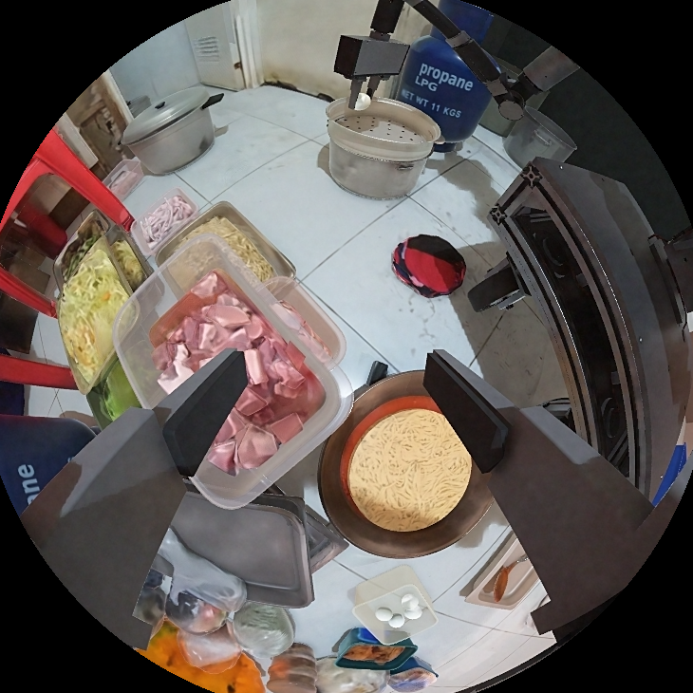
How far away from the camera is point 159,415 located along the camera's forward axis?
0.040 meters

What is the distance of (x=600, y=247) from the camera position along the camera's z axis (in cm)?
16.3

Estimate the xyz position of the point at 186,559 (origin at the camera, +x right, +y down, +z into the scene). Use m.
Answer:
(-0.309, 0.411, 0.294)

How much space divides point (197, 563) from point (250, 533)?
154mm

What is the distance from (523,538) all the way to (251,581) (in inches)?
23.07

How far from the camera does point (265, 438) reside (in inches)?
13.24

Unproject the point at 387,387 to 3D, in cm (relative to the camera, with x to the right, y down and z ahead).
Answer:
(7.2, 7.2, 43.7)

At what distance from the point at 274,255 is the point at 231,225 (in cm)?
14.5

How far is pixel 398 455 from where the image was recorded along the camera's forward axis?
0.424 meters

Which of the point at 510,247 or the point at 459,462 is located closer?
the point at 510,247

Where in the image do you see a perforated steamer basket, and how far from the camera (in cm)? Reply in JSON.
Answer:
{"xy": [421, 127], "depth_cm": 49.5}

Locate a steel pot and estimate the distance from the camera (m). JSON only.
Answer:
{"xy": [390, 182], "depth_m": 0.531}

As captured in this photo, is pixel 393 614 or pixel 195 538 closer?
pixel 195 538

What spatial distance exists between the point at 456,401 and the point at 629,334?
304 millimetres

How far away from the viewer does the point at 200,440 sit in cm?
4.6

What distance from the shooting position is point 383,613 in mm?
349

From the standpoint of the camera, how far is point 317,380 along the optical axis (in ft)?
1.252

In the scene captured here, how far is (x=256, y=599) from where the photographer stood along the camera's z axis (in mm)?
298

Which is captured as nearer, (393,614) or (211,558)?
(211,558)
